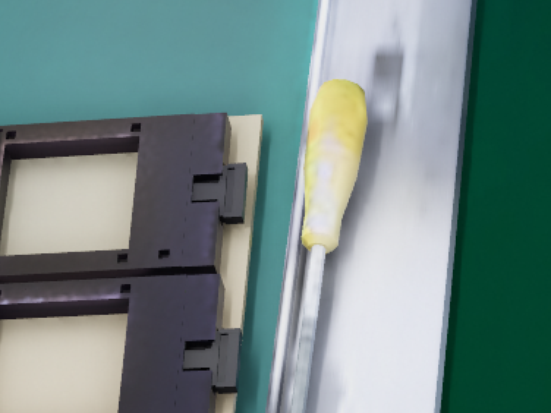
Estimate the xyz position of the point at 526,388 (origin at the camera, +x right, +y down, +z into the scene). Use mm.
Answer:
(67, 49, 796)

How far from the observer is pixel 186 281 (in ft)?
2.65

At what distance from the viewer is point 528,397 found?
31.26 inches

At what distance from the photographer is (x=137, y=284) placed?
0.81m

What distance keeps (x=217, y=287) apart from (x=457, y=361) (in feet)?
0.22

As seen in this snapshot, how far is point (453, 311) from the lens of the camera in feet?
2.67

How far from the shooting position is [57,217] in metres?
0.84

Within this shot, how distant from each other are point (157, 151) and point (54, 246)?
0.129 ft

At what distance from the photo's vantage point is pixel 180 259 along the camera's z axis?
32.03 inches

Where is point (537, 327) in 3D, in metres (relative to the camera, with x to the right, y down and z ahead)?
(0.071, 0.033, 0.806)

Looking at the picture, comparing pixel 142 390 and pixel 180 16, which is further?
pixel 180 16

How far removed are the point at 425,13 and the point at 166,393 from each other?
5.86 inches

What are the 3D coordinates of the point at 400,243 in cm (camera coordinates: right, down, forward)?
(3.4, 1.0, 81.9)

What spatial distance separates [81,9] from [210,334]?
0.14 m

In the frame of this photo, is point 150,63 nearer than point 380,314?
No

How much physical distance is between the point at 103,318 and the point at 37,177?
0.06m

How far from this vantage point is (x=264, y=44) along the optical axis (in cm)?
87.1

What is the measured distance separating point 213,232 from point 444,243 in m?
0.06

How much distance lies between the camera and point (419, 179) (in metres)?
0.83

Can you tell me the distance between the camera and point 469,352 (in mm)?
805
